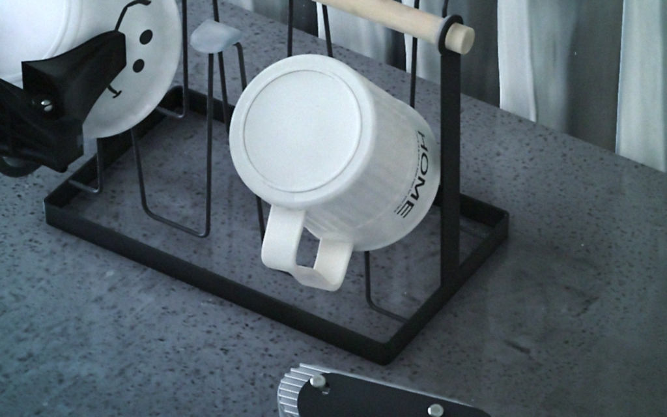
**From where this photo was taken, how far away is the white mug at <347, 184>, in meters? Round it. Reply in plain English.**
About 1.3 metres.

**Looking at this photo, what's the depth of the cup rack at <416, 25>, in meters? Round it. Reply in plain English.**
Depth: 1.3 metres.

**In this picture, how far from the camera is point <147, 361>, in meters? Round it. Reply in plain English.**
It's about 1.4 metres away.

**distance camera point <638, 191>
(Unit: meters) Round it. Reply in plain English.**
Point <638, 191> sits about 1.5 metres away.

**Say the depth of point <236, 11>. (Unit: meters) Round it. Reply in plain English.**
1.6 metres from the camera.

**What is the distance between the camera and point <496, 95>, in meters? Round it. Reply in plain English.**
That's 1.6 metres.

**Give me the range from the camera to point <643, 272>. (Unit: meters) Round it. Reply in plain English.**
Roughly 1.4 metres.

